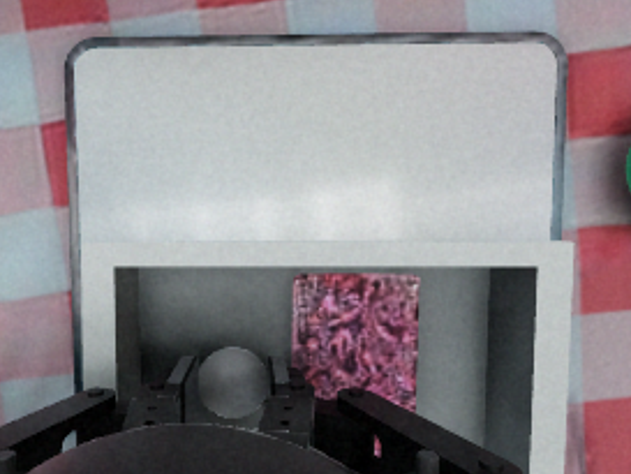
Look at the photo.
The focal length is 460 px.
Seen from the camera, pixel <181, 47> lies at a depth of 206 mm.
Along the camera's viewing axis, pixel <156, 114> is 205 mm out.
From the look of it, pixel <28, 310> is 201 mm from the camera.
Of pixel <114, 354> and pixel <40, 75>, the one with the larger depth is pixel <40, 75>.
Pixel <611, 290> sits 240 mm from the camera.
